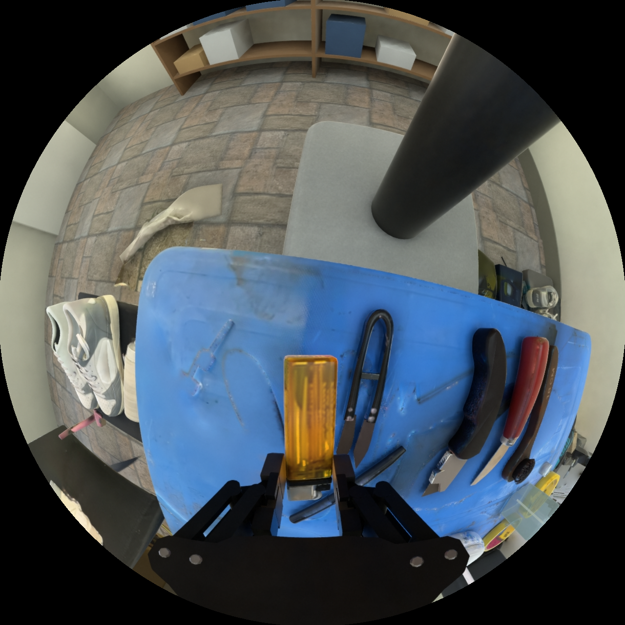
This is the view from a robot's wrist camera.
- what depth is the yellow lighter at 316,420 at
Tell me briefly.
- Depth: 88 mm.
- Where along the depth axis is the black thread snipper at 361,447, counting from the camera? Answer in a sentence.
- I'd say 134 mm.
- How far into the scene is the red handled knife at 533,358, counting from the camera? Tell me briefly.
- Approximately 118 mm.
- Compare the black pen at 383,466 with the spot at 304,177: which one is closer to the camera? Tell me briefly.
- The black pen at 383,466, I think.
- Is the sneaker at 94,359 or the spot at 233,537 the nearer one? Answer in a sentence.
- It's the spot at 233,537.
